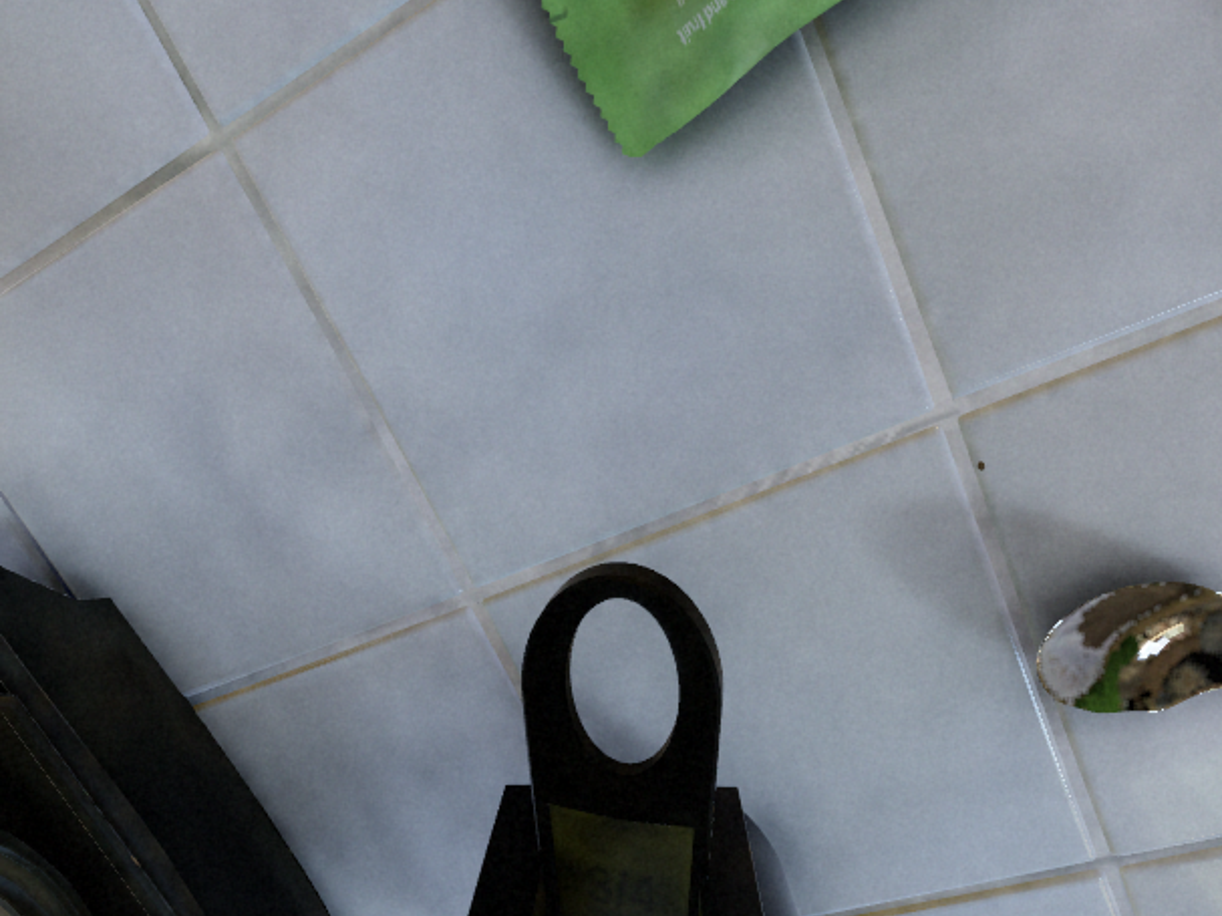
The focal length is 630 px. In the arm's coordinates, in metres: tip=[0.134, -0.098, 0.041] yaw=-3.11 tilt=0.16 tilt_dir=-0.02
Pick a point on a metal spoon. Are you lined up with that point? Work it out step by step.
Metal spoon: at (1174, 625)
Going straight down, the gripper lands at: (670, 641)
Gap right in the image ≈ 0.100 m
Gap up in the image ≈ 0.015 m
Image right, in the arm's axes = (cos(yaw), sin(yaw)) = (cos(-3.11), sin(-3.11)) = (-1.000, -0.032)
Image up, in the arm's axes = (-sin(yaw), cos(yaw)) = (0.032, -1.000)
Move = gap right × image right + gap up × image up = 0.100 × (-1.000, -0.032) + 0.015 × (0.032, -1.000) = (-0.100, -0.018) m
Goal = tip + move = (0.134, -0.098) + (-0.100, -0.018) = (0.034, -0.116) m
Length of the move = √((-0.100)² + (-0.018)²) = 0.102 m
Lined up (within 0.02 m)? 0.102 ≥ 0.02, so no
